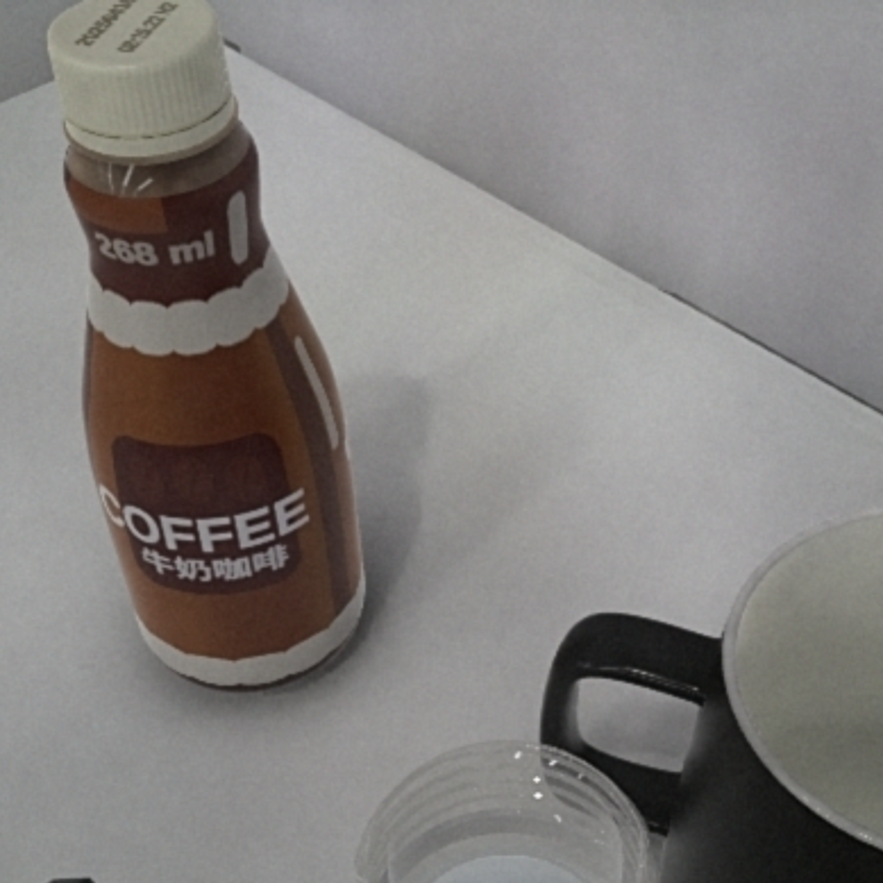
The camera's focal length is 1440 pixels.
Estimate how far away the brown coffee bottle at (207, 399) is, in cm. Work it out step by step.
Real span ≈ 5.5 cm
Endpoints: (81, 418), (335, 381)
Span in the image = √((335 - 81)² + (418 - 381)²) = 257 px
Distance from the camera = focal length · real span / span in the image = 1440 · 5.5 / 257 = 30.8 cm
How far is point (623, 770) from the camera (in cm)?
31.3
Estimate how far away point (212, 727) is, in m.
0.358
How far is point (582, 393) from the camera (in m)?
0.444
